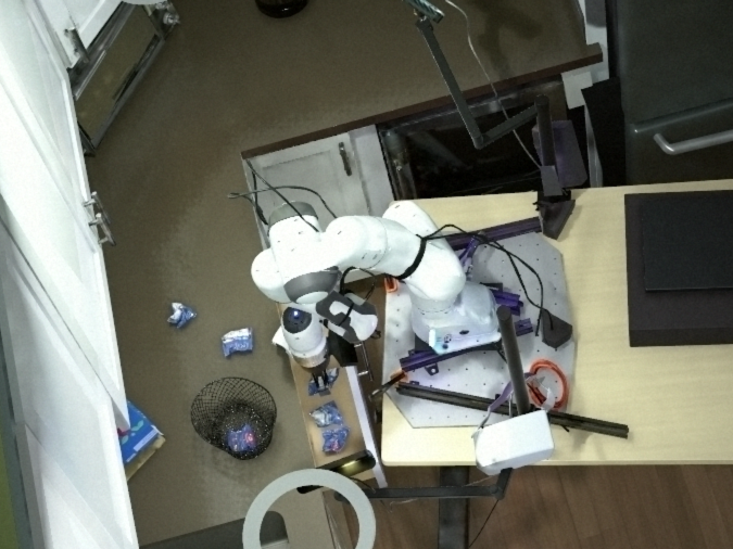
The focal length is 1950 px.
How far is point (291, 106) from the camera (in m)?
4.842
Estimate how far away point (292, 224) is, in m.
4.002
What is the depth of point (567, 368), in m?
4.469
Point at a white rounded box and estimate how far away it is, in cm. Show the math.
Position in the image: (520, 445)
Endpoints: (471, 435), (546, 413)
Apparent size = √((546 - 471)² + (435 - 413)²) = 78 px
True size ≈ 16.8 cm
Depth = focal length · true size / apparent size = 1950 · 16.8 / 78 = 420.0 cm
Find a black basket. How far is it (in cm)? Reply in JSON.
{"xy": [238, 454], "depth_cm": 436.5}
